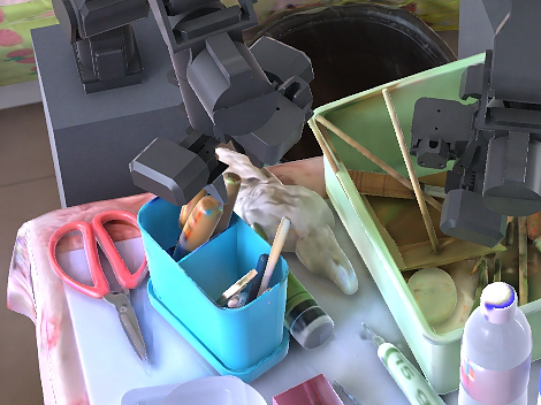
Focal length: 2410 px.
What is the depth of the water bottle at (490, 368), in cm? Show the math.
True span ≈ 6.3 cm
Edges: (460, 366), (529, 371)
Span in the image = √((529 − 460)² + (371 − 366)²) = 69 px
Depth = focal length × true span ÷ span in the image = 2410 × 6.3 ÷ 69 = 220.0 cm
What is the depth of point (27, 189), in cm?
305.2
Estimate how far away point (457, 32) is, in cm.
322.3
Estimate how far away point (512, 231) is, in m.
2.44
